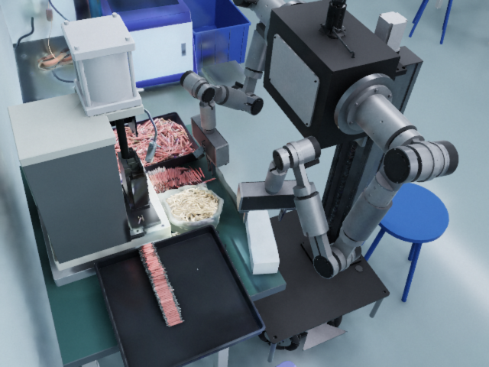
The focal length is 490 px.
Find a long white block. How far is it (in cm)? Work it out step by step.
Pixel: (257, 241)
Endpoints: (248, 243), (274, 240)
Size in the image = sqrt((274 - 248)^2 + (243 - 240)^2) = 26 px
Physical size: about 7.6 cm
Distance = focal length * physical size / size in the image = 490 * 7.6 / 26 = 143.2 cm
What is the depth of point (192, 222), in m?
1.39
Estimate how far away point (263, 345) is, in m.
2.01
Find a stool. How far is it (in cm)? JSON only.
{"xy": [422, 211], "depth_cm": 196.2}
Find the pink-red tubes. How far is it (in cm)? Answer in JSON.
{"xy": [185, 151], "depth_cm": 164.5}
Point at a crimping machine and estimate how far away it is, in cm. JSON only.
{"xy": [77, 204], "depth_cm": 115.4}
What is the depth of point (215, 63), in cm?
332.6
